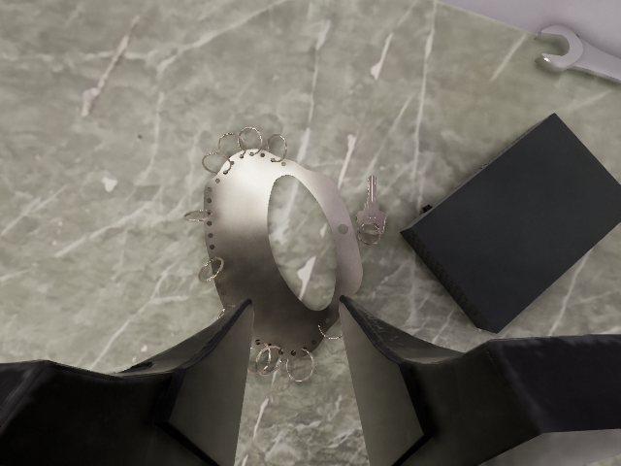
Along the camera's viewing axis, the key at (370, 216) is 23.9 centimeters out.
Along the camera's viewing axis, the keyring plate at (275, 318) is 22.3 centimeters out.
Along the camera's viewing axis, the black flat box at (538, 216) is 22.2 centimeters out.
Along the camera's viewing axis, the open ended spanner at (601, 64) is 26.6 centimeters out.
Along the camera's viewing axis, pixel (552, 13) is 26.4 centimeters out.
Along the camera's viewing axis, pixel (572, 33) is 26.8 centimeters out.
